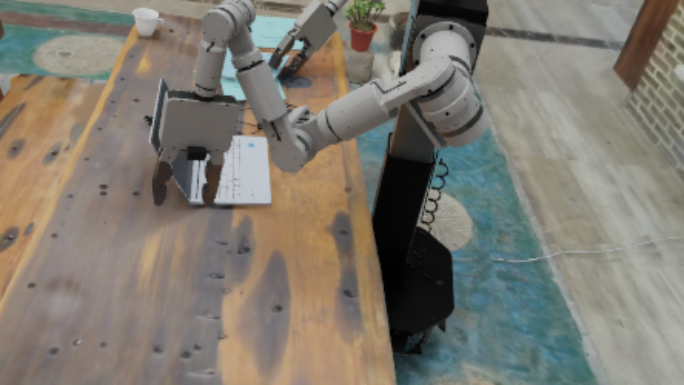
Judging by eye, the small potted plant at <361, 36> is 3.49 m from the camera.
Judging by eye, the white cup at <150, 17> is 2.36 m from the camera.
Judging by eye, the surface at <144, 22> is 2.29 m from the camera.
Judging by eye, the surface at <409, 261> is 2.23 m from the camera.
Judging by eye, the surface at <284, 20> is 2.63 m from the camera.
Judging by eye, the surface at <387, 168> is 1.83 m from the camera.
